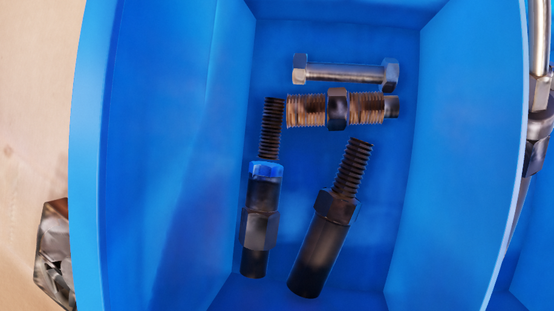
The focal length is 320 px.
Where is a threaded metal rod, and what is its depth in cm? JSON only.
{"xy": [254, 252], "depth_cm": 17.7}
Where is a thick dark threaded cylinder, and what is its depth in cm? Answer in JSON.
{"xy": [333, 209], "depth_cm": 16.2}
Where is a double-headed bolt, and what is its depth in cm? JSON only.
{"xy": [372, 73], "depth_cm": 16.6}
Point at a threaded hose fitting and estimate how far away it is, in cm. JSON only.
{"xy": [337, 108], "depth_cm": 16.5}
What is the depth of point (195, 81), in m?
0.113
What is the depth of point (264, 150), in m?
0.178
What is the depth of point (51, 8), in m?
0.237
